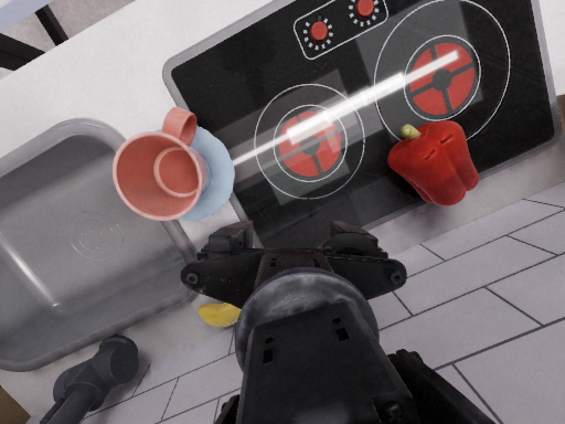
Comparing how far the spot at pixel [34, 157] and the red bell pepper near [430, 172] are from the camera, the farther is the spot at pixel [34, 157].
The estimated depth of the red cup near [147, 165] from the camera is 7 inches.
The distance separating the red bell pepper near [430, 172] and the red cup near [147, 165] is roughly 8 inches.
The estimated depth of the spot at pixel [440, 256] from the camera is 8 inches.
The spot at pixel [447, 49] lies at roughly 7 inches from the camera.
